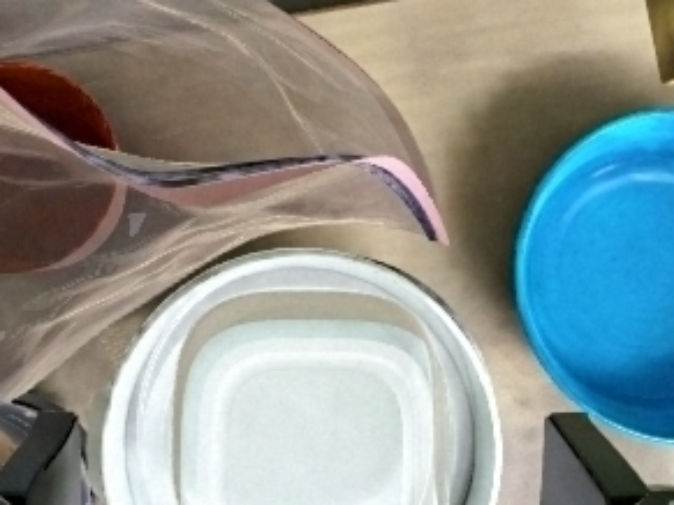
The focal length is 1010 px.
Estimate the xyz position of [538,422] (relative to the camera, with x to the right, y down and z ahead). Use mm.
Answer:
(77, 65, 396)

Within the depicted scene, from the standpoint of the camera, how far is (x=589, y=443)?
0.566 feet

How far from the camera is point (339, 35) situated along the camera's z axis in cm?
39.7

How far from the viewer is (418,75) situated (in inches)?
15.66

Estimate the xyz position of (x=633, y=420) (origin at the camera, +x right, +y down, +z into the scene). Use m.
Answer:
(0.103, 0.058, 0.364)

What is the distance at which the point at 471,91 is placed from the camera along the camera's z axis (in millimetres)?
399

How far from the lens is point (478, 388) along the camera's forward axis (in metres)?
0.240

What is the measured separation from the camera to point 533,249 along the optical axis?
38.8 cm

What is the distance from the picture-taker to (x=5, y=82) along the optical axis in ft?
1.149

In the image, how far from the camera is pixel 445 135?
398 millimetres

